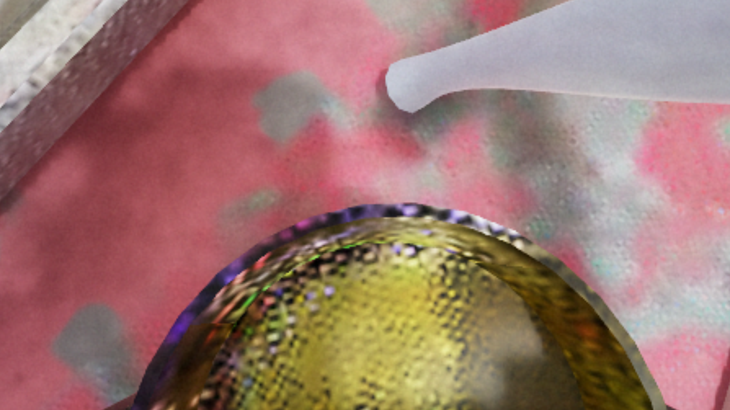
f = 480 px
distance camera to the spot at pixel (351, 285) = 9.3 centimetres
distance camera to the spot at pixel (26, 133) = 12.6 centimetres
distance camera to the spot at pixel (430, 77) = 11.7 centimetres
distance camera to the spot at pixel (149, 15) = 13.3 centimetres
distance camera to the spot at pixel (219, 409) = 8.9 centimetres
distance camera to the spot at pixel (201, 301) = 6.9 centimetres
